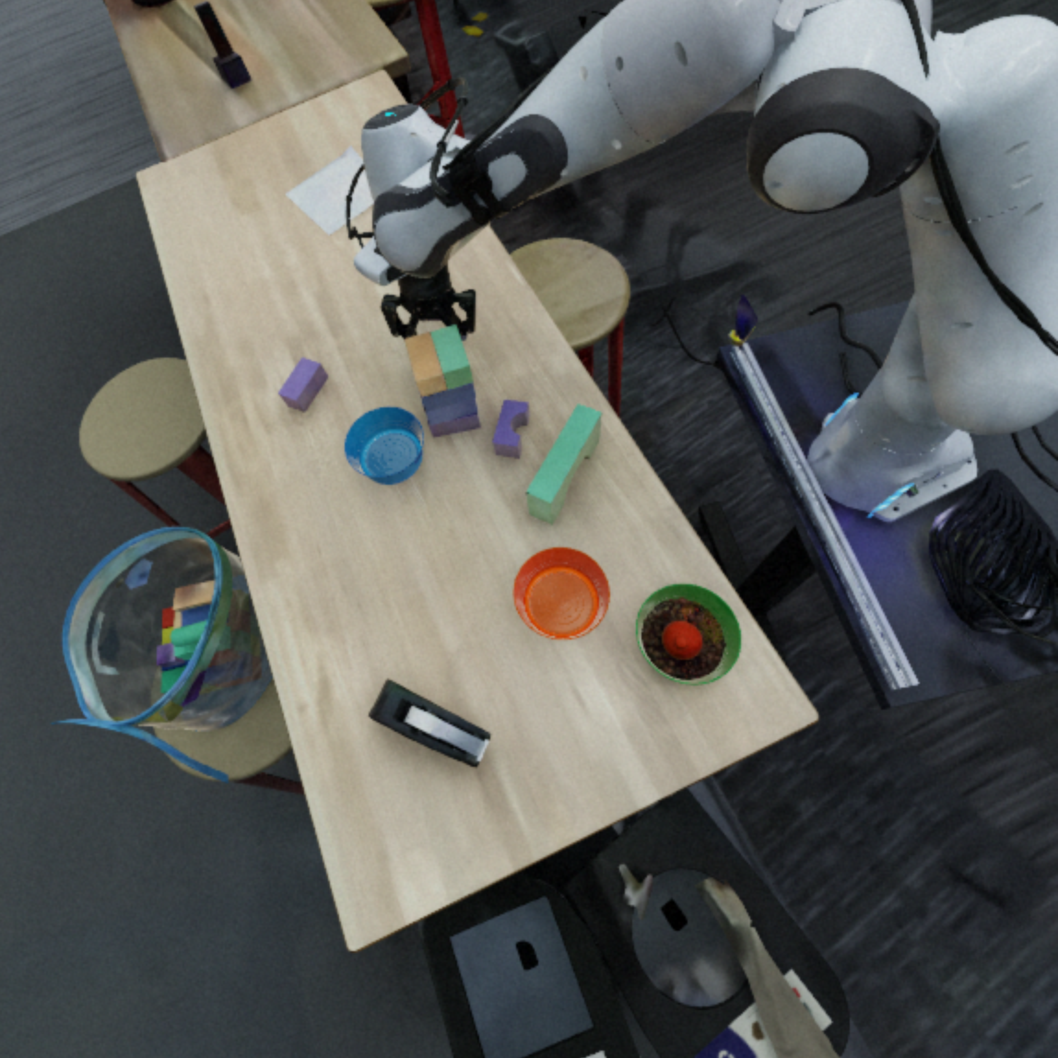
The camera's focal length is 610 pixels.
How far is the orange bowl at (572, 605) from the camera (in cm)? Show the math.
Real size ≈ 12.2 cm
Edges: (512, 593), (610, 593)
Size in the image = 610 - 512 = 98 px
Distance = focal length × real size / size in the image = 610 × 12.2 / 98 = 75.9 cm
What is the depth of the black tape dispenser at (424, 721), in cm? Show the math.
Real size ≈ 14.1 cm
Edges: (377, 697), (483, 753)
Size in the image = √((483 - 377)² + (753 - 697)²) = 120 px
Distance = focal length × real size / size in the image = 610 × 14.1 / 120 = 71.7 cm
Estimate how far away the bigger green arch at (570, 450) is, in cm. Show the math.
Real size ≈ 16.8 cm
Edges: (534, 516), (594, 409)
Size in the image = √((594 - 534)² + (516 - 409)²) = 123 px
Distance = focal length × real size / size in the image = 610 × 16.8 / 123 = 83.3 cm
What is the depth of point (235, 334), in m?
1.098
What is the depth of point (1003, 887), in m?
1.385
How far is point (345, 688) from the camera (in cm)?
80.4
